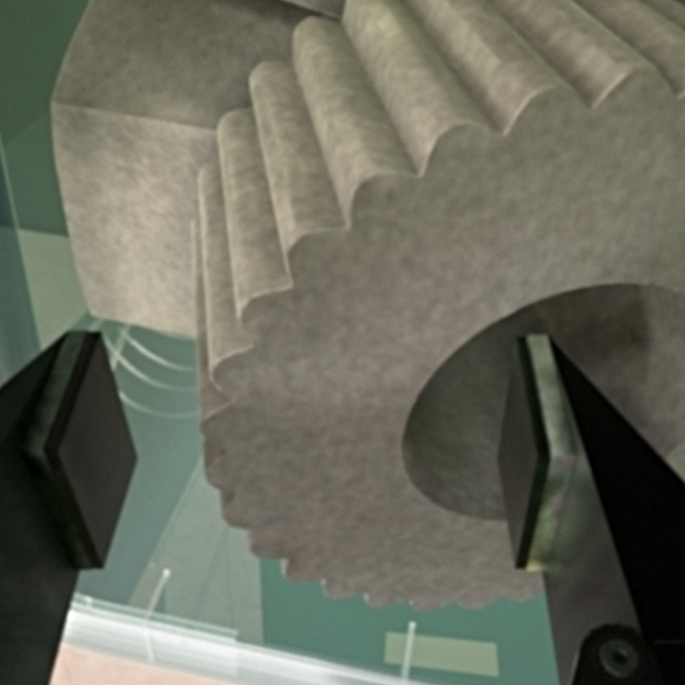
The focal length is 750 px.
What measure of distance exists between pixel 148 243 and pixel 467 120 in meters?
0.092

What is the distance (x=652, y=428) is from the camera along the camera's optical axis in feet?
0.419

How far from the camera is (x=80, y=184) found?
147mm

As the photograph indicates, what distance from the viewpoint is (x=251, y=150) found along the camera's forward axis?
11.2 centimetres

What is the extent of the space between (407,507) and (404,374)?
3.0cm

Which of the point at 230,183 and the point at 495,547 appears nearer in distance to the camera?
the point at 230,183

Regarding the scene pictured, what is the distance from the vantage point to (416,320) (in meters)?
0.094

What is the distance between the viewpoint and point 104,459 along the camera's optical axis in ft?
0.345

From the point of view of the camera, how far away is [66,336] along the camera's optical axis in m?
0.102

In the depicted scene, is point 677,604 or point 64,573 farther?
point 64,573

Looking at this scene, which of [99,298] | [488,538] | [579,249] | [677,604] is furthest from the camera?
[99,298]

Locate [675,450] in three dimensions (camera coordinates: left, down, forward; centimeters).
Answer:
(-5.5, 1.8, 12.3)

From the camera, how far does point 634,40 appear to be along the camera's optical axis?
0.290 feet

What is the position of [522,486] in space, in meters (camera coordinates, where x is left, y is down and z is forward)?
(-0.024, 0.019, 0.099)

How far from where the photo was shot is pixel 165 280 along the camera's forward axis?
15.7 centimetres

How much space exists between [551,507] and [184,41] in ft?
0.347

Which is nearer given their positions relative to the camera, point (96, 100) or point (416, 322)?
point (416, 322)

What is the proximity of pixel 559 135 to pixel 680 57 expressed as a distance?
1.7cm

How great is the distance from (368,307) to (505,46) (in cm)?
3.4

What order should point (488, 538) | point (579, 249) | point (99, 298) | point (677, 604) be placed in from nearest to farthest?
point (677, 604)
point (579, 249)
point (488, 538)
point (99, 298)

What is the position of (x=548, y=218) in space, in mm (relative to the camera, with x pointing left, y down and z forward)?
(-24, -14, 87)

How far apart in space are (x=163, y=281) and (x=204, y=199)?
0.134 feet

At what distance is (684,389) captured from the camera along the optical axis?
4.83 inches
